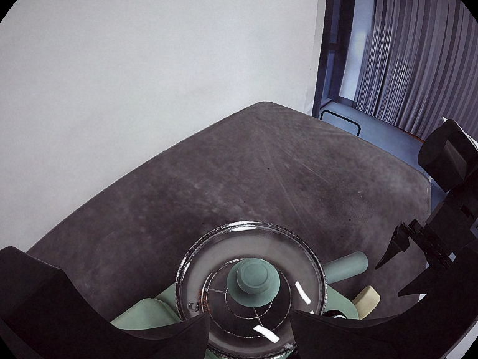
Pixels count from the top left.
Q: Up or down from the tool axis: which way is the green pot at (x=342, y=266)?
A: down
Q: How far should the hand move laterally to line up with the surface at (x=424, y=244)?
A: 19.7 centimetres right
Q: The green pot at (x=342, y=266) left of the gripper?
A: no
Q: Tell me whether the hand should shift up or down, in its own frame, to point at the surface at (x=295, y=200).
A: down
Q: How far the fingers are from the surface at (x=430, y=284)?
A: roughly 23.8 centimetres
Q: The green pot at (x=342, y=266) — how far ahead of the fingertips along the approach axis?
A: roughly 9.4 centimetres
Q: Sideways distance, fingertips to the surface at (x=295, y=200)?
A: 12.1 centimetres right
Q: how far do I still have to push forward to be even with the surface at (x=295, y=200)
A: roughly 33.3 centimetres
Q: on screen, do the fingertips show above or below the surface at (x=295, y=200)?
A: below
